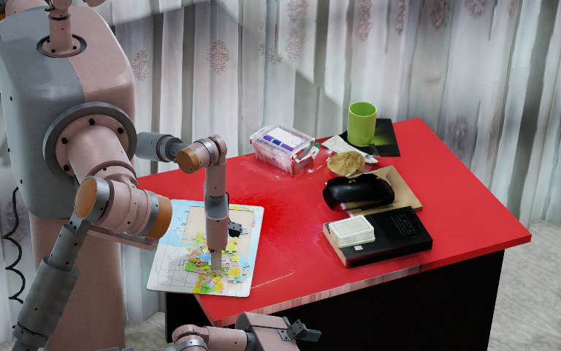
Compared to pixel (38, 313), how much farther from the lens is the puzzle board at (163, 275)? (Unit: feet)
2.3

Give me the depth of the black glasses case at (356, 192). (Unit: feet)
9.8

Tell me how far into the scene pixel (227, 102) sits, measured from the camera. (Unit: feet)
10.3

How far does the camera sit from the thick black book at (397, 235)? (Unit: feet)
9.5

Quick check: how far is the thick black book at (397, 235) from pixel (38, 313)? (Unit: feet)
3.4

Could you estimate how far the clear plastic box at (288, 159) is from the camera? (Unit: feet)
10.1

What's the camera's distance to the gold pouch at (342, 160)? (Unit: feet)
10.2

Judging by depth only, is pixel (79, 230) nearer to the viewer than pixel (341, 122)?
Yes.

